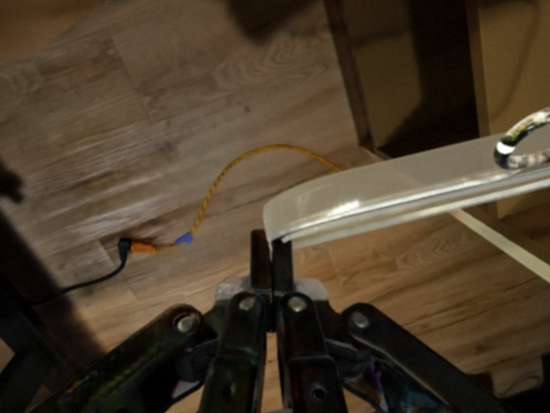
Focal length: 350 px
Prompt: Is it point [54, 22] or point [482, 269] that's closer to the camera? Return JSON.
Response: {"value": "point [54, 22]"}

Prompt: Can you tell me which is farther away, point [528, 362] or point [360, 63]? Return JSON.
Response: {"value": "point [528, 362]"}

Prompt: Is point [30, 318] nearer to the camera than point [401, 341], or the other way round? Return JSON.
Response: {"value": "point [401, 341]"}

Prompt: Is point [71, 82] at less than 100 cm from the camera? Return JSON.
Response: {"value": true}

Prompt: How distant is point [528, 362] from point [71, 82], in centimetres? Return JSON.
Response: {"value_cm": 135.8}

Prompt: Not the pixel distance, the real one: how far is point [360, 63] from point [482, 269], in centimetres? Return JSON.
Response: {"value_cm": 63.3}

